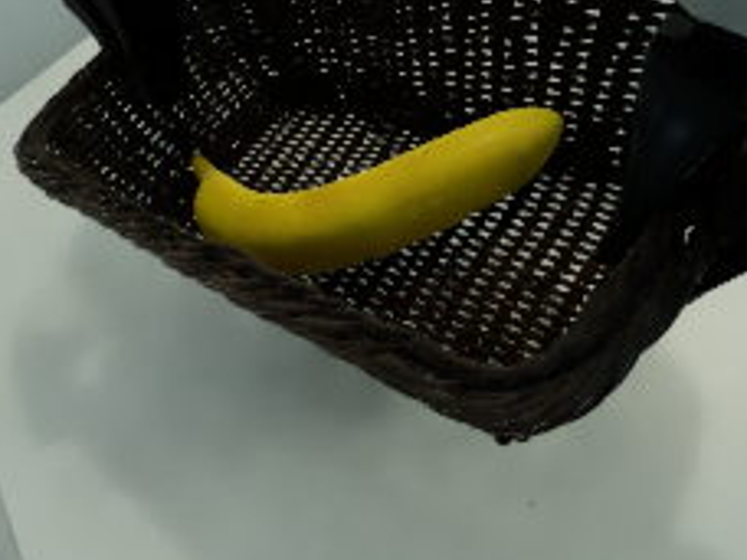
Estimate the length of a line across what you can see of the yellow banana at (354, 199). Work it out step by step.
True span ≈ 15.8 cm
Opposite edges: (196, 222), (533, 174)
Span in the image = √((533 - 196)² + (222 - 174)²) = 340 px
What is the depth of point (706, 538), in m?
0.249
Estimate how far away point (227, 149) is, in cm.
38.4
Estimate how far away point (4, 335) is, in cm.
48.5
